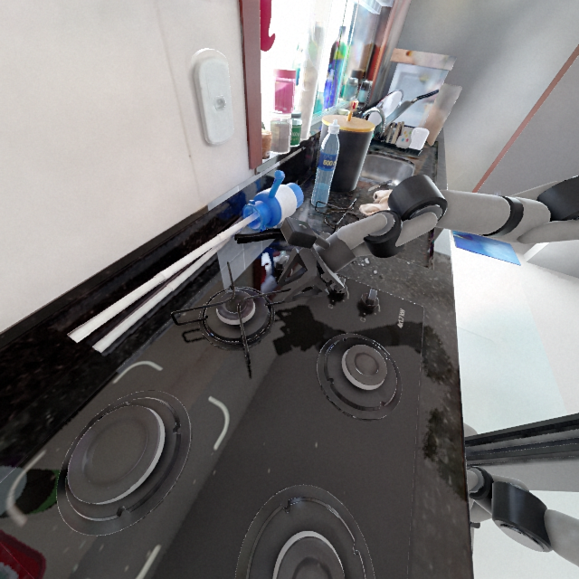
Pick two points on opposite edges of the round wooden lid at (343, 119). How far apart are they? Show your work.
True size ≈ 18.4 cm
Endpoints: (324, 116), (374, 124)
Size in the image = √((374 - 324)² + (124 - 116)²) = 51 px
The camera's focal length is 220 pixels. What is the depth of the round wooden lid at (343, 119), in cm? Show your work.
Depth = focal length × true size / size in the image = 220 × 18.4 / 51 = 79.4 cm
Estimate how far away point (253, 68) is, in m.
0.466
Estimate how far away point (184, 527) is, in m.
0.240
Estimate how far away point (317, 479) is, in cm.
27.6
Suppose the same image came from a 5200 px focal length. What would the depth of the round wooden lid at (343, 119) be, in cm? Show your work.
Depth = focal length × true size / size in the image = 5200 × 18.4 / 51 = 1876.1 cm
